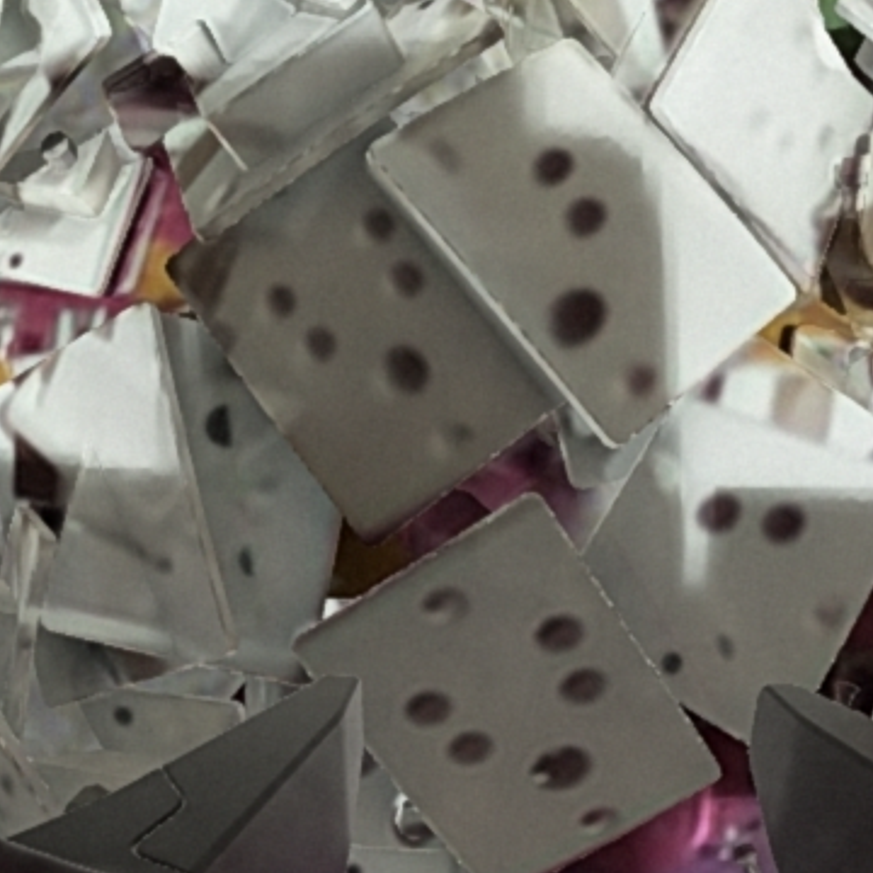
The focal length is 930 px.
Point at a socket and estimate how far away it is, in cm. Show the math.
Pixel: (508, 702)
Endpoints: (393, 783), (628, 627)
Apparent size = √((628 - 393)² + (783 - 627)²) = 282 px
Real size ≈ 4.3 cm
Distance = focal length × real size / apparent size = 930 × 4.3 / 282 = 14.2 cm
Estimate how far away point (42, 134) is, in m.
0.151
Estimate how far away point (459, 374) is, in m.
0.137
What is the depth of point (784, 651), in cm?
14.1
